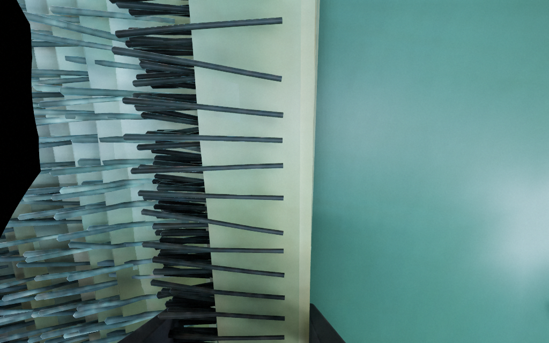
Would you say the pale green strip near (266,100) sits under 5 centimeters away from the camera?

No.

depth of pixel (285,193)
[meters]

Approx. 0.083 meters.

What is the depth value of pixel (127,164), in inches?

Approx. 4.3 inches.

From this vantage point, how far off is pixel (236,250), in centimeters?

Approx. 8.7 centimeters.

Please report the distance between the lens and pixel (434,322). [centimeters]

Approx. 13.3 centimeters.

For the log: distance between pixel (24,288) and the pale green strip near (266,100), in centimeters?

Approx. 13.1 centimeters.

